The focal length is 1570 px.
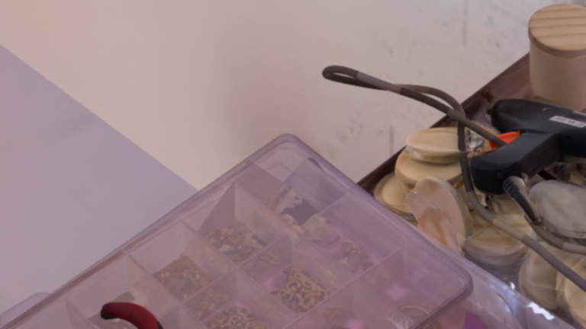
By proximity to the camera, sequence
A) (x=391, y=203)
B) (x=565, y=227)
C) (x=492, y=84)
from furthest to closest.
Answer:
(x=492, y=84) → (x=391, y=203) → (x=565, y=227)

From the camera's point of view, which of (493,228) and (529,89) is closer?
(493,228)

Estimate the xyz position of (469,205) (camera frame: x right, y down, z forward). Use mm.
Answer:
(117, 27, 1042)

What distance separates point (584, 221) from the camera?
0.998 metres

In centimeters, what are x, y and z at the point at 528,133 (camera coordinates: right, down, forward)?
(16.0, -2.1, 106.9)

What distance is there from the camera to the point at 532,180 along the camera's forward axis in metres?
1.063

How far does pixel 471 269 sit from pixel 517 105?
0.550 feet

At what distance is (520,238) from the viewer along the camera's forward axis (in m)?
0.973

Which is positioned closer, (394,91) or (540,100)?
(394,91)

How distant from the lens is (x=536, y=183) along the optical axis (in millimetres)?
1059

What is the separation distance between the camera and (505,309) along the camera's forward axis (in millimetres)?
1002

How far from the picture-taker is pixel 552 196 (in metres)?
1.012

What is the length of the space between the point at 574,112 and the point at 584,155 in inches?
1.91

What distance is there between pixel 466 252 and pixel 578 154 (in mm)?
108

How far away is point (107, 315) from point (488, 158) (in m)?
0.268

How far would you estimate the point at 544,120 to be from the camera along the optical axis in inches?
42.50

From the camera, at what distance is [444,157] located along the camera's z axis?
41.11 inches

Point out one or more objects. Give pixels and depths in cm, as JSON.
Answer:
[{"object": "black hot glue gun", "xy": [508, 171], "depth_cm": 100.8}, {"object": "wooden candle lid", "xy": [563, 28], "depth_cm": 110.8}]
